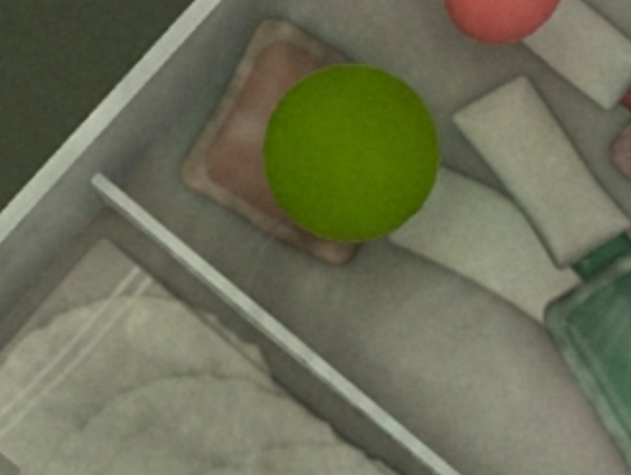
Tell me if the green ball at pixel (328, 162) is nearer to the camera than 2.7 inches.
Answer: no
What's the z-distance of pixel (154, 351) from the camera? A rough figure will do.
Answer: 8 inches
the depth at pixel (24, 381)? A rough figure will do.
Answer: 7 inches
